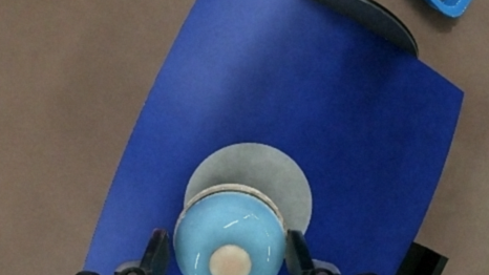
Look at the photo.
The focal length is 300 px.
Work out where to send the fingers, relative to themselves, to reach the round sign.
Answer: 0.100 meters to the right; 0.130 meters up; 0.052 meters forward.
